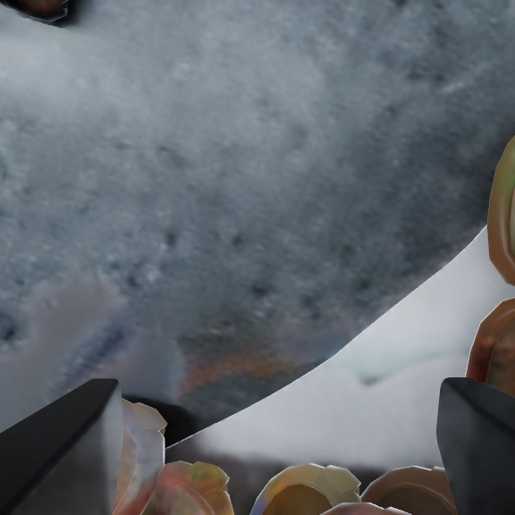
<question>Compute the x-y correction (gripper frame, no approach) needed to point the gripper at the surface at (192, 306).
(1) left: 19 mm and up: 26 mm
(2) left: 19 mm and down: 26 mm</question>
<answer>2</answer>
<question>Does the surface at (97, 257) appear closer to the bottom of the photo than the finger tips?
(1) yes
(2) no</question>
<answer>2</answer>
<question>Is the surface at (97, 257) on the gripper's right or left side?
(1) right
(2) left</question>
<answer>2</answer>
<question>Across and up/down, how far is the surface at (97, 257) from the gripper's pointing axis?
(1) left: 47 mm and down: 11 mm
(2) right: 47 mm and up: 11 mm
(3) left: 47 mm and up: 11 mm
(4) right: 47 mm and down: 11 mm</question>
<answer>1</answer>
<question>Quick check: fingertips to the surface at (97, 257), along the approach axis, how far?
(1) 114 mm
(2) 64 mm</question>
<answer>1</answer>
